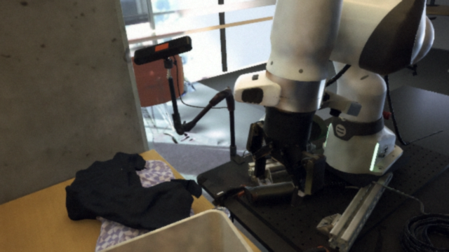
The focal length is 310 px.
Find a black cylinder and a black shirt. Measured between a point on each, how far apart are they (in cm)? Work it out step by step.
Black cylinder: pixel (274, 192), depth ≈ 77.4 cm
Black shirt: pixel (121, 184), depth ≈ 76.5 cm
Offset across the image ≈ 38.4 cm
Depth offset = 77.4 − 76.5 = 0.9 cm
Distance = √(offset across the image² + depth offset²) = √(38.4² + 0.9²) = 38.4 cm
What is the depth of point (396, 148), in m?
0.865
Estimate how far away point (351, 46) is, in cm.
42.3
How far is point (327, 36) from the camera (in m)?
0.381
